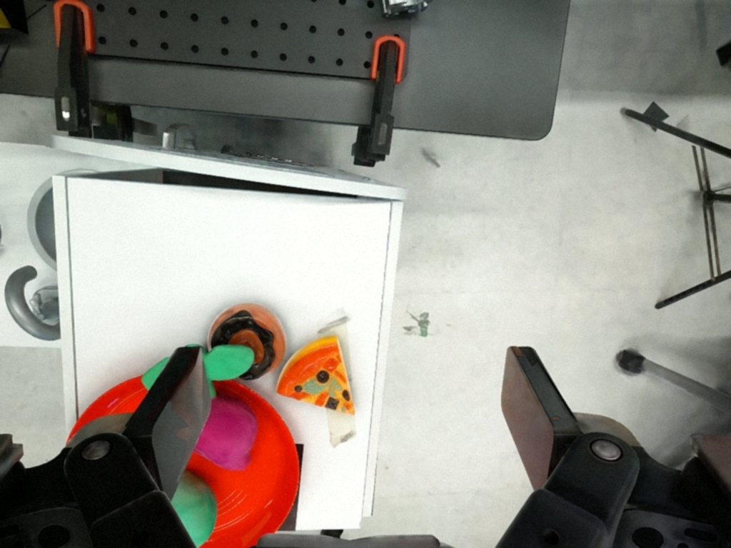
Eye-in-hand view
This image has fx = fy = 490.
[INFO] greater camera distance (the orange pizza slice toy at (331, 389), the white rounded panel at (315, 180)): The orange pizza slice toy.
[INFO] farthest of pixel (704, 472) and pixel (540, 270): Pixel (540, 270).
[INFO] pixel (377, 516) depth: 1.4 meters.
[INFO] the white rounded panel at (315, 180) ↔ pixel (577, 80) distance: 1.1 meters.
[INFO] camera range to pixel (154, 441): 0.1 meters.
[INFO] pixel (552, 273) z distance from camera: 1.3 meters.
